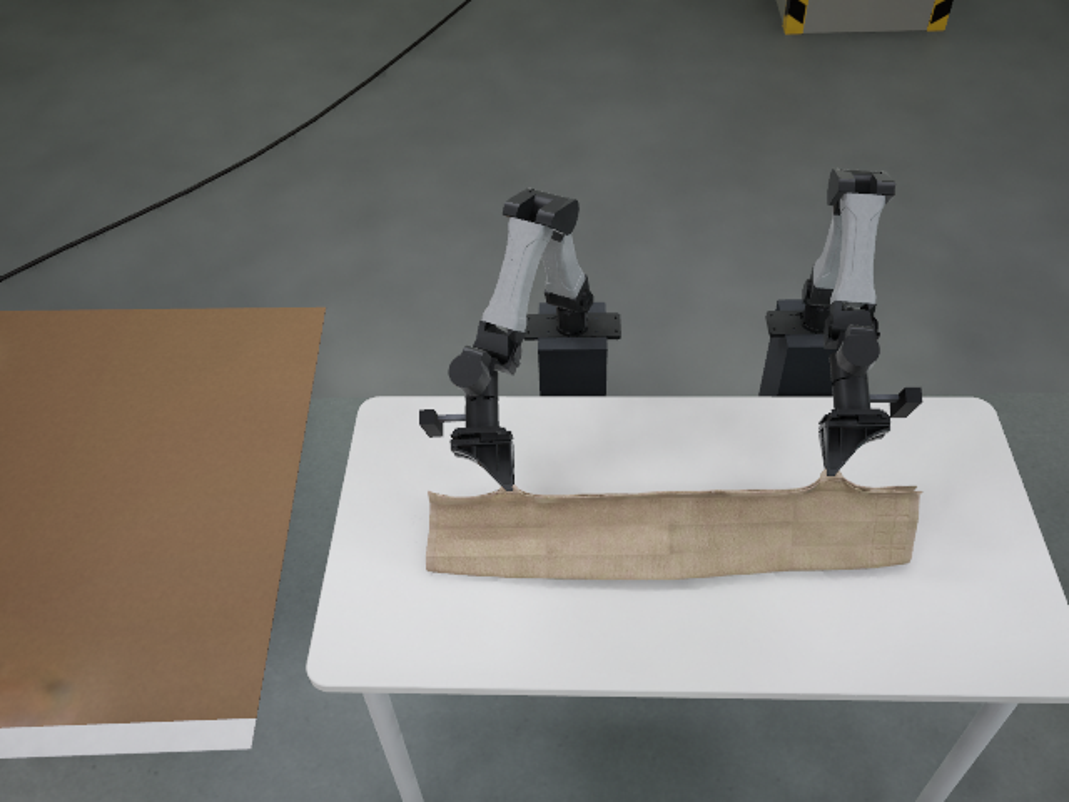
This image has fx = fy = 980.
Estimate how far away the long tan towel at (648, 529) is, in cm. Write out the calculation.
True span ≈ 79.6 cm
Opposite edges: (427, 540), (918, 516)
Span in the image = √((918 - 427)² + (540 - 516)²) = 492 px
Distance from the camera = focal length × true span / span in the image = 980 × 79.6 / 492 = 158.6 cm
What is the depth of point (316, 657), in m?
1.533
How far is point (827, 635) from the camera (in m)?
1.527
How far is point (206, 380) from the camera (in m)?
3.032
